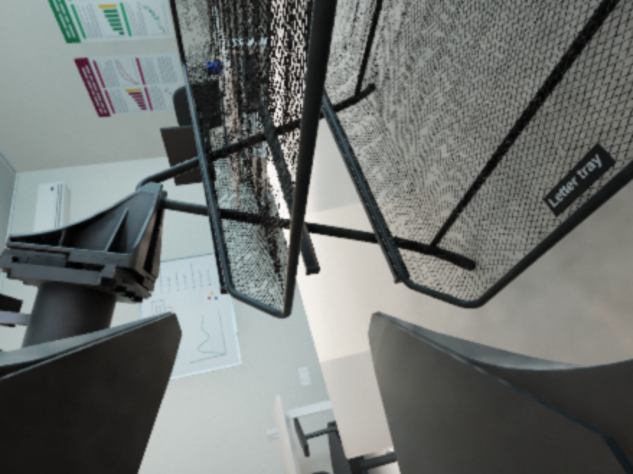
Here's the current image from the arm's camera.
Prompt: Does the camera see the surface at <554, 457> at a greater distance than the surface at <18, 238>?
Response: no

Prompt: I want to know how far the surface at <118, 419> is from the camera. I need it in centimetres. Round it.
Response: roughly 8cm

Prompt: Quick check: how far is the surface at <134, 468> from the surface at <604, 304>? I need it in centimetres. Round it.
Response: roughly 26cm

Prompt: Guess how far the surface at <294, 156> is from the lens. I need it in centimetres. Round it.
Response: roughly 15cm

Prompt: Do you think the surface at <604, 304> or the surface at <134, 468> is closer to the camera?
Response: the surface at <134, 468>

